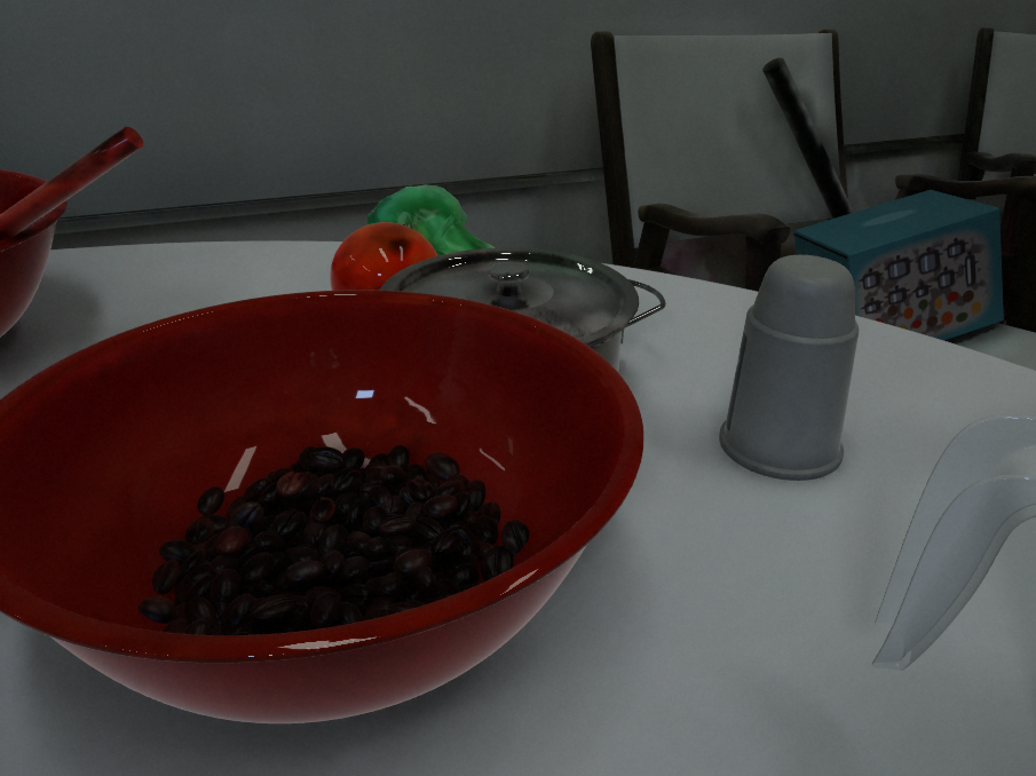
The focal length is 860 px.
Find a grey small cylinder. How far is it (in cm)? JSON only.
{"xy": [788, 402], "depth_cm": 28.9}
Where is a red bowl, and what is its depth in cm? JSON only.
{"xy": [87, 529], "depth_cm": 22.1}
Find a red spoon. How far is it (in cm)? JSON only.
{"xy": [53, 191], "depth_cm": 30.3}
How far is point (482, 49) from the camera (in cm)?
121.7
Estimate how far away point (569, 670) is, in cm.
21.8
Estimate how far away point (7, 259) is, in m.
0.318
